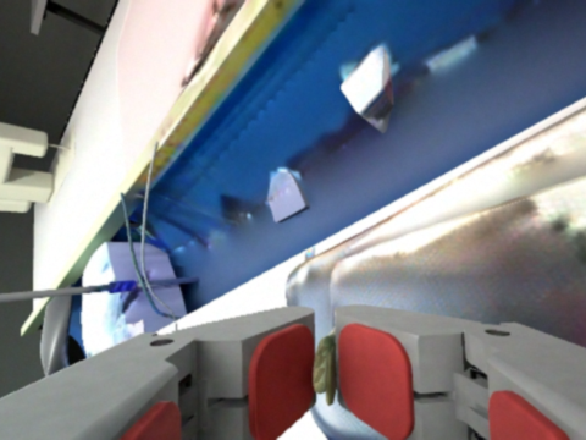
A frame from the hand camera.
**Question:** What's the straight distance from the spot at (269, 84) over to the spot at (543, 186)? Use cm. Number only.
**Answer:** 45.2

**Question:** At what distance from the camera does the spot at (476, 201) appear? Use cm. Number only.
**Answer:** 19.4

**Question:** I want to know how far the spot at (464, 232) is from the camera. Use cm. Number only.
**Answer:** 18.4

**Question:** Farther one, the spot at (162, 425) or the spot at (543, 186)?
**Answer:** spot at (543, 186)

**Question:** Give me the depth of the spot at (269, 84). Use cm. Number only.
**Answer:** 51.3

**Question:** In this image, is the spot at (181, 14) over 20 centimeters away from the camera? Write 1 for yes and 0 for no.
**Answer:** 1

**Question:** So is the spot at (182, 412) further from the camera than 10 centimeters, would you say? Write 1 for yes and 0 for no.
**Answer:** 0

